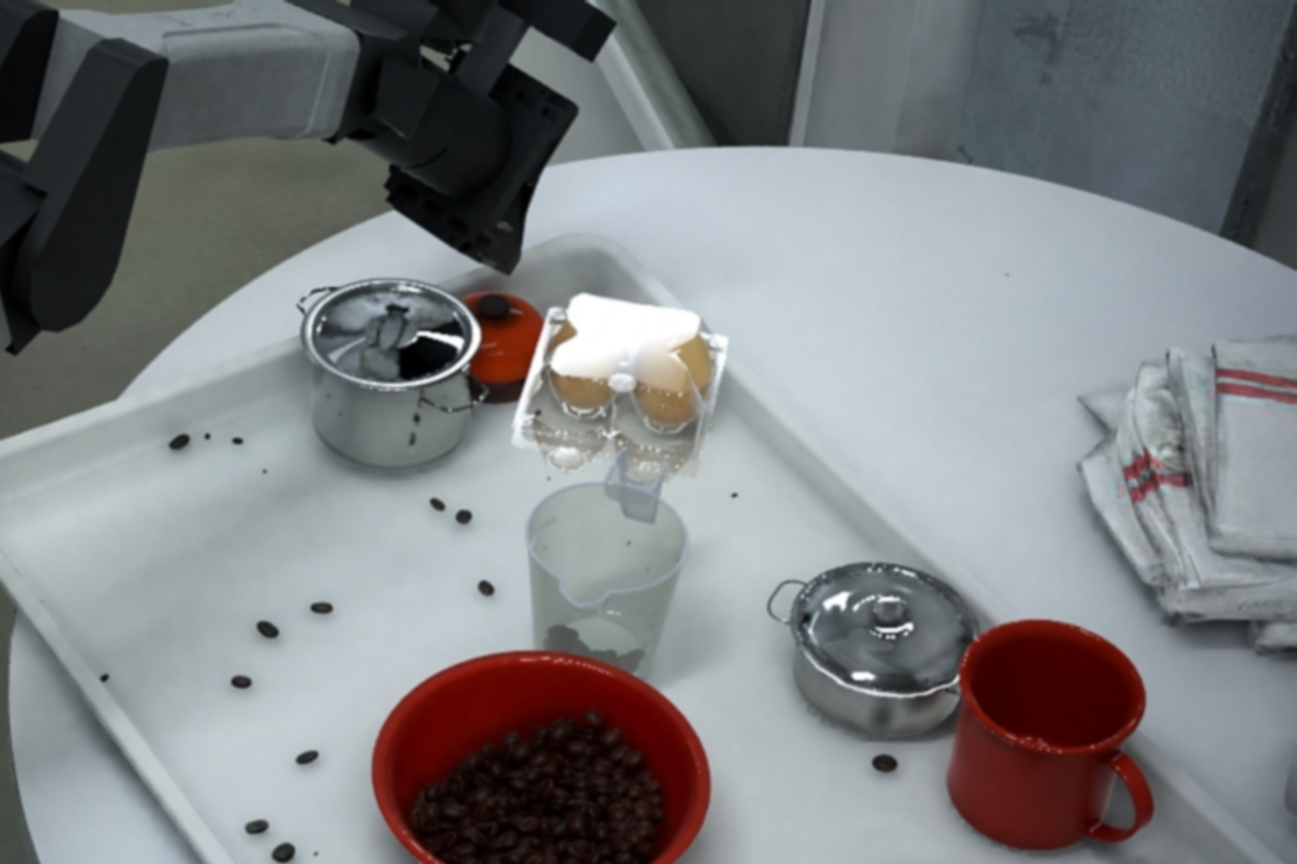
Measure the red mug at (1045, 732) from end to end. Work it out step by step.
Real span ≈ 11.4 cm
Opposite edges: (1037, 620), (1054, 850)
Span in the image = √((1054 - 1037)² + (850 - 620)²) = 231 px
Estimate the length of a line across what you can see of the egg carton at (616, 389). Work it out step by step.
Real span ≈ 10.6 cm
Opposite edges: (529, 369), (713, 413)
Span in the image = √((713 - 529)² + (413 - 369)²) = 189 px
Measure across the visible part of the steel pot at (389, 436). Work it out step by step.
Real span ≈ 8.9 cm
Opposite edges: (311, 416), (470, 415)
Span in the image = √((470 - 311)² + (416 - 415)²) = 159 px
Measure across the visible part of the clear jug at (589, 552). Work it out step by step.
Real span ≈ 8.1 cm
Opposite edges: (524, 535), (678, 576)
Span in the image = √((678 - 524)² + (576 - 535)²) = 159 px
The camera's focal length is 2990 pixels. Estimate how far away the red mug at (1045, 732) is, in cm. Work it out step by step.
Depth = focal length × real span / span in the image = 2990 × 11.4 / 231 = 147.6 cm
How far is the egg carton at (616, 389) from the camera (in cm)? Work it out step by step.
Depth = focal length × real span / span in the image = 2990 × 10.6 / 189 = 167.7 cm
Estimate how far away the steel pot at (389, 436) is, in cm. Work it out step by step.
Depth = focal length × real span / span in the image = 2990 × 8.9 / 159 = 167.4 cm
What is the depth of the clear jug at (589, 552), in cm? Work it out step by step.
Depth = focal length × real span / span in the image = 2990 × 8.1 / 159 = 152.3 cm
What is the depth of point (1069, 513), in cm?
167.7
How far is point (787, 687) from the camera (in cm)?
155.9
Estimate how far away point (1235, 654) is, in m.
1.599
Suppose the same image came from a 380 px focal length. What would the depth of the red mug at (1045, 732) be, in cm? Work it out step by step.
Depth = focal length × real span / span in the image = 380 × 11.4 / 231 = 18.8 cm
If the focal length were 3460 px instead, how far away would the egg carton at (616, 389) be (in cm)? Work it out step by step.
Depth = focal length × real span / span in the image = 3460 × 10.6 / 189 = 194.1 cm
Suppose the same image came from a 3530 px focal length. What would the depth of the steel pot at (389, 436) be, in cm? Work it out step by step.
Depth = focal length × real span / span in the image = 3530 × 8.9 / 159 = 197.6 cm
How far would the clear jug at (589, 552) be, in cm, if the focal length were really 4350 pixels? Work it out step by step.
Depth = focal length × real span / span in the image = 4350 × 8.1 / 159 = 221.6 cm
